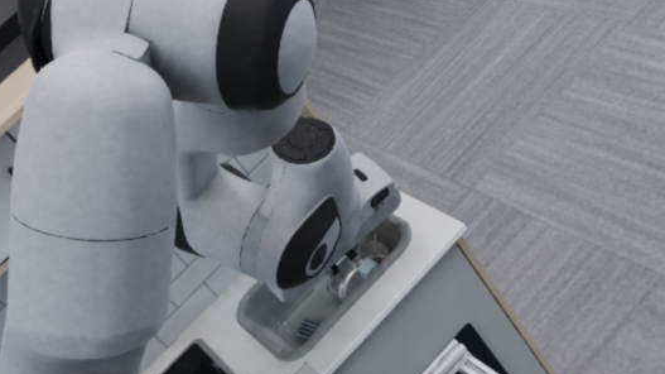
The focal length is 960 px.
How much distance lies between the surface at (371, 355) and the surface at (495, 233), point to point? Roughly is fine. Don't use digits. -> Three feet
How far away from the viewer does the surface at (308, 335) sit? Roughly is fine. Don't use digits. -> Four feet
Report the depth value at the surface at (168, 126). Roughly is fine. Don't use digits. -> Two feet
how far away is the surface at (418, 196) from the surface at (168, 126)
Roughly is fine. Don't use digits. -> Six feet
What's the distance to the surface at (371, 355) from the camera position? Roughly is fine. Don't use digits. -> Four feet
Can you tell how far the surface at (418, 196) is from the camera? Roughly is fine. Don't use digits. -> Eight feet
